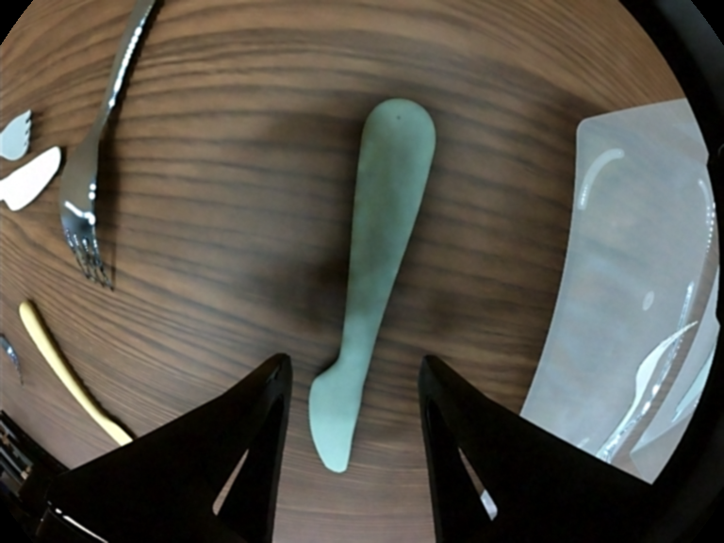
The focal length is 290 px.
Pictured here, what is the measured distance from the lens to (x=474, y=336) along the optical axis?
0.11 meters

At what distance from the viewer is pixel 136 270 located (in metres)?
0.10

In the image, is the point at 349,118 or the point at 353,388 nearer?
the point at 349,118

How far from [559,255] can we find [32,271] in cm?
28.0

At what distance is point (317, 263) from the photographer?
100 millimetres

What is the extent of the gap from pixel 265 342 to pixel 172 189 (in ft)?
0.23

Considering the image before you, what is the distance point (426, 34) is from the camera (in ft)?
0.24

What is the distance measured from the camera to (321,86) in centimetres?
8.0

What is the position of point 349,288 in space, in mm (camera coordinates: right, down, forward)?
(-4, 6, 97)

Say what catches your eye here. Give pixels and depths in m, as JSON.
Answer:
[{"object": "yellow knife", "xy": [40, 336], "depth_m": 0.102}, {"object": "pale green knife", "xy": [400, 171], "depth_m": 0.082}, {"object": "silver fork", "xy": [79, 170], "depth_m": 0.068}, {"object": "white knife", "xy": [51, 159], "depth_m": 0.073}]

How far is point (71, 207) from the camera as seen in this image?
0.234 feet

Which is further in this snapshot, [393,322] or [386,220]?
[393,322]

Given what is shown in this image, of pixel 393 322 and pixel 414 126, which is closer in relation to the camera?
pixel 414 126

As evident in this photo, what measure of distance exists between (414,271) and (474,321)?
34mm

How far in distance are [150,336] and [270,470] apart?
0.09 meters

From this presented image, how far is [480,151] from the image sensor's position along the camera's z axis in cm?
8.8

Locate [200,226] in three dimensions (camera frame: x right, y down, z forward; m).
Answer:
(-0.058, -0.016, 0.094)

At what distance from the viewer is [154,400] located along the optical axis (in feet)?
0.41
